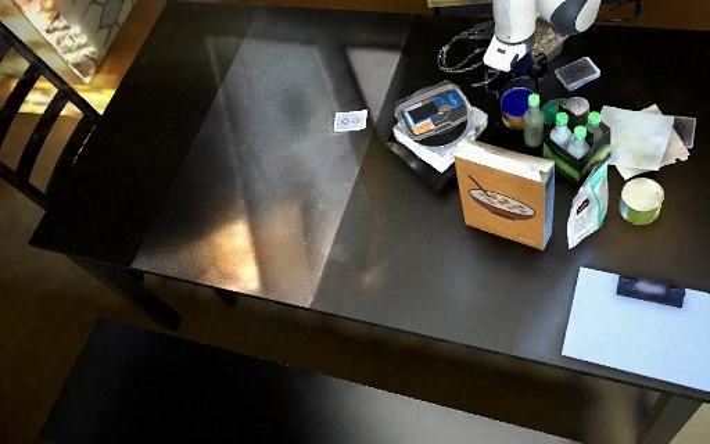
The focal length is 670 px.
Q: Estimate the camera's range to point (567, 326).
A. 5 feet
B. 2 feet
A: A.
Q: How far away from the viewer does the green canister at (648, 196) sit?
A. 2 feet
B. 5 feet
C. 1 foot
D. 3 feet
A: B.
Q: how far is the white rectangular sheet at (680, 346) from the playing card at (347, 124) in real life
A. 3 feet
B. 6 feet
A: A.
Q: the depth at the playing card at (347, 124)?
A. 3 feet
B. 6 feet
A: B.
